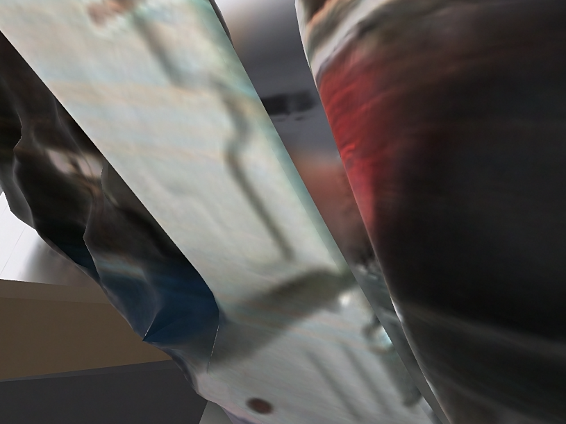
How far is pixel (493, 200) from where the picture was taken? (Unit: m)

0.073 m

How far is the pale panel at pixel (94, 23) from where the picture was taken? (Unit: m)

0.083 m

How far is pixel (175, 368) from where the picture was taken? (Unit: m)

0.372 m

